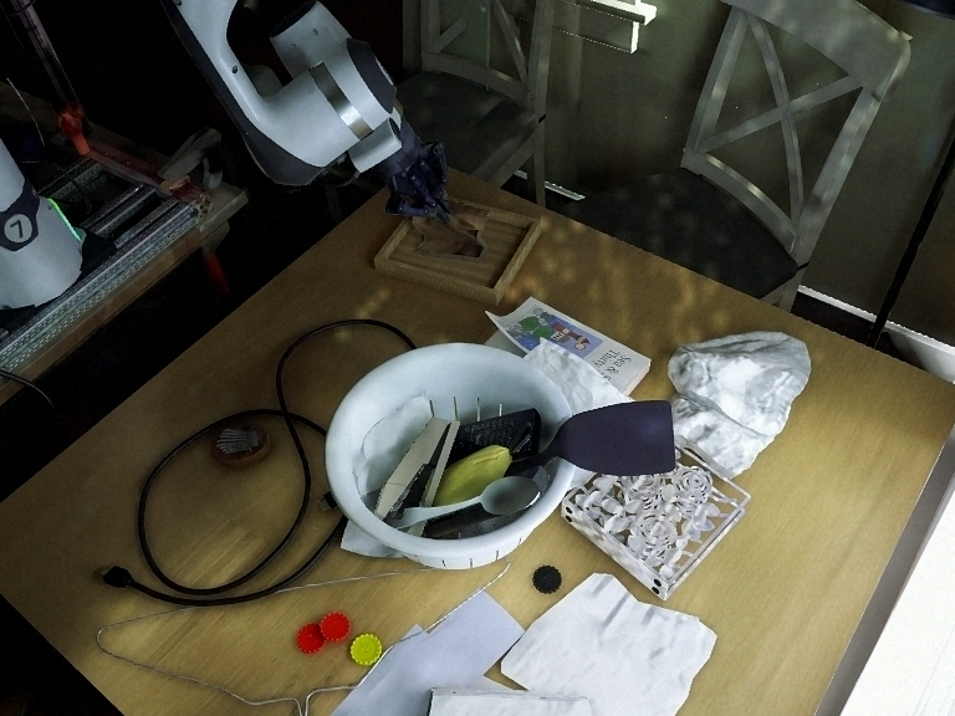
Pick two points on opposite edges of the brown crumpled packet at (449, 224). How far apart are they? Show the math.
Actual size ≈ 8.7 cm
Opposite edges: (445, 258), (453, 201)
Size in pixels = √((453 - 445)² + (258 - 201)²) = 58 px
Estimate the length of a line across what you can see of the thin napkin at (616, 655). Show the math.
Actual size ≈ 16.6 cm
Opposite edges: (540, 617), (688, 691)
Size in pixels = √((688 - 540)² + (691 - 617)²) = 165 px
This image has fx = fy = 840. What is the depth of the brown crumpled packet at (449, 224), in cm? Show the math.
Distance from the camera = focal length · actual size / size in pixels = 840 · 8.7 / 58 = 126.0 cm
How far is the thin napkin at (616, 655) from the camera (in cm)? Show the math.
Distance from the camera = focal length · actual size / size in pixels = 840 · 16.6 / 165 = 84.5 cm
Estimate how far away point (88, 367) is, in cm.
121.2
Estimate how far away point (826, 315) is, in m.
2.028
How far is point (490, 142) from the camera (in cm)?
186.4
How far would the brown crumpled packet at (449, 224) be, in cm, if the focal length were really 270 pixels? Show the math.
Distance from the camera = focal length · actual size / size in pixels = 270 · 8.7 / 58 = 40.5 cm
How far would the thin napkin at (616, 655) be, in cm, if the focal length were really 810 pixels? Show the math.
Distance from the camera = focal length · actual size / size in pixels = 810 · 16.6 / 165 = 81.5 cm
